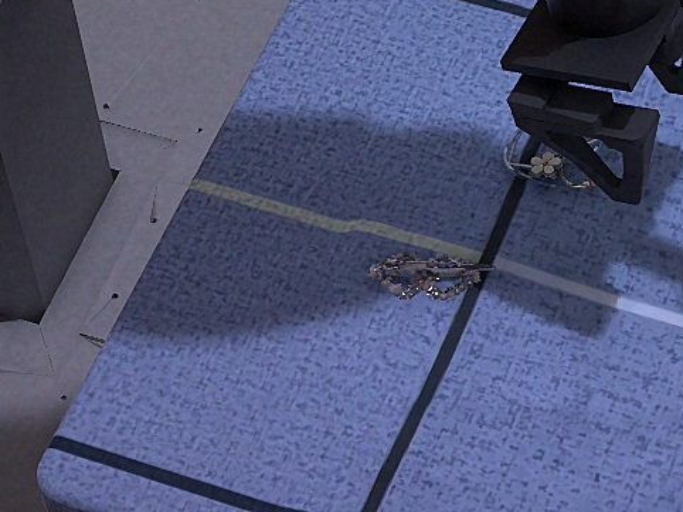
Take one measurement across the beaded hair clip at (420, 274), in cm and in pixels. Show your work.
Actual size ≈ 5.6 cm
Opposite edges: (367, 273), (480, 277)
Size in pixels = sqrt((480 - 367)^2 + (277 - 273)^2) = 113 px
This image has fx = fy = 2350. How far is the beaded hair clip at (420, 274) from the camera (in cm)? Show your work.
Distance = focal length * actual size / size in pixels = 2350 * 5.6 / 113 = 116.5 cm
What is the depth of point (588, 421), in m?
1.119
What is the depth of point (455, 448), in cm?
110.9
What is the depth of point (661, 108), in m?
1.237
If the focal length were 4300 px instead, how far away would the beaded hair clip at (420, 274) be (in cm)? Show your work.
Distance = focal length * actual size / size in pixels = 4300 * 5.6 / 113 = 213.1 cm
